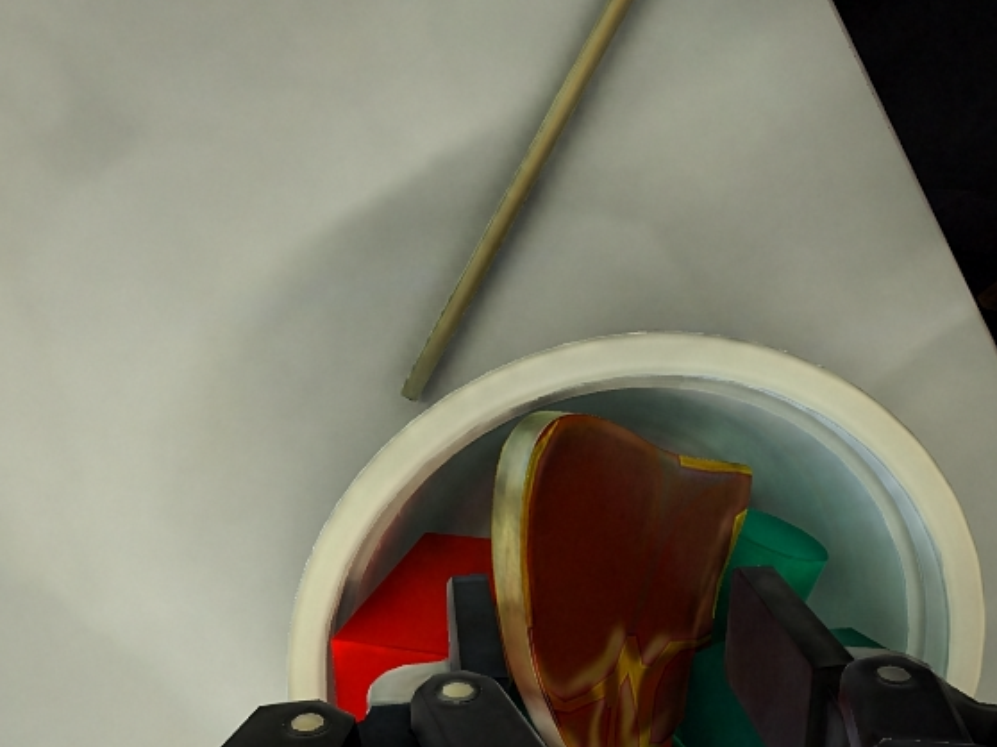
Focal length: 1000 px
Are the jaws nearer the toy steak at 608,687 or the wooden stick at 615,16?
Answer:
the toy steak
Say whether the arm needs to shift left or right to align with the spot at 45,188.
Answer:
left
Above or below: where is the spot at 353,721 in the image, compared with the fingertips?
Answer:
below
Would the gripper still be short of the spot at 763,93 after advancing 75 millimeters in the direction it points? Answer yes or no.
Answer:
yes
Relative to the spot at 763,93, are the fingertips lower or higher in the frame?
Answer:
lower
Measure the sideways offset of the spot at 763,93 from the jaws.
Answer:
right by 52 millimeters
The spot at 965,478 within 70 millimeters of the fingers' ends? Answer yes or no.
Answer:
no
